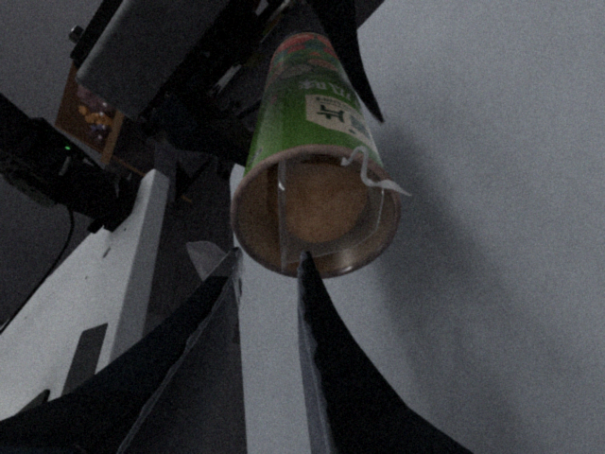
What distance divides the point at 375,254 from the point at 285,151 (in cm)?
6.2

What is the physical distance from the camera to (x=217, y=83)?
20.0cm

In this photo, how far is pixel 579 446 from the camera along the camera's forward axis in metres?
0.131

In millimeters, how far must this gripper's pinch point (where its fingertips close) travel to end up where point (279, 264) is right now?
39

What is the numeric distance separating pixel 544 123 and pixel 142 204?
0.458 metres

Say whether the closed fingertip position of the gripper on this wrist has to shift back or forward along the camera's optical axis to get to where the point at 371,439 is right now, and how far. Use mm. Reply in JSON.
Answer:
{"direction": "back", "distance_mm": 63}

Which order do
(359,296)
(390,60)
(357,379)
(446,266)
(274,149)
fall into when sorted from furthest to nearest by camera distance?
(390,60) > (359,296) > (446,266) > (274,149) > (357,379)

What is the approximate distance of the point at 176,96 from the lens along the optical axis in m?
0.186

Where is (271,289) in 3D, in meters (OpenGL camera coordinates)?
(-0.029, -0.060, -0.313)

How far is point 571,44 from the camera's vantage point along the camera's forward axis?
0.214m

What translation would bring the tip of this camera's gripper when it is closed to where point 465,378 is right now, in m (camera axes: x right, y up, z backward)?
(0.094, -0.066, -0.053)

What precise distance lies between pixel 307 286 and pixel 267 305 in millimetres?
221

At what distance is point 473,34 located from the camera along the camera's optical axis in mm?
282

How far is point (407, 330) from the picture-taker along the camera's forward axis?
202 millimetres

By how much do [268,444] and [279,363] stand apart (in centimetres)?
5.4

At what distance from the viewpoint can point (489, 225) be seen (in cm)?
19.7

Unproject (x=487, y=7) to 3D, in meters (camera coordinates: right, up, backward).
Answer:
(0.161, 0.191, -0.286)

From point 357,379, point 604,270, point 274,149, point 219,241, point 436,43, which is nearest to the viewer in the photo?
point 357,379

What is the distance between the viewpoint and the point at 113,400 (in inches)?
2.40

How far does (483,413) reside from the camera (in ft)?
0.515

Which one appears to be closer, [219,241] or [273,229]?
[273,229]

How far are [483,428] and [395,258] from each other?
10.8 cm

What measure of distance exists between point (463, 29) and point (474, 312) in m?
0.255

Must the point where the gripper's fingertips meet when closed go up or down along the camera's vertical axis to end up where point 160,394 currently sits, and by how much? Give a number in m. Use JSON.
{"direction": "down", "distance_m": 0.021}

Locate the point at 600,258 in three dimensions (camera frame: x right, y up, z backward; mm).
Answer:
(139, -15, -153)

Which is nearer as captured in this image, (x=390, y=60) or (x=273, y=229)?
(x=273, y=229)
